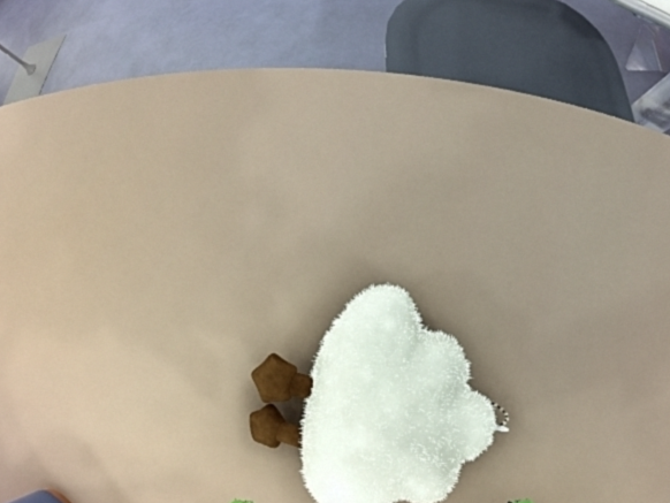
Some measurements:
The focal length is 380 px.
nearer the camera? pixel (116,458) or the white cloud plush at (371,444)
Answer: the white cloud plush at (371,444)
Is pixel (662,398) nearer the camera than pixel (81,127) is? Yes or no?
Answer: yes
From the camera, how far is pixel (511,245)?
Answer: about 6.7 inches
